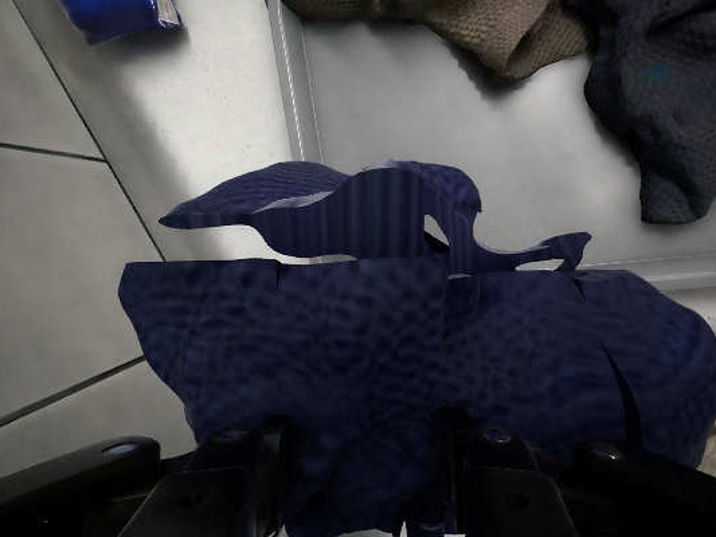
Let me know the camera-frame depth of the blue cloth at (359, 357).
about 8.5 centimetres
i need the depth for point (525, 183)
about 24.7 centimetres
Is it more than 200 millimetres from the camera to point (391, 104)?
yep
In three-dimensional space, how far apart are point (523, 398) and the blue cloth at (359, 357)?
about 5.0 centimetres
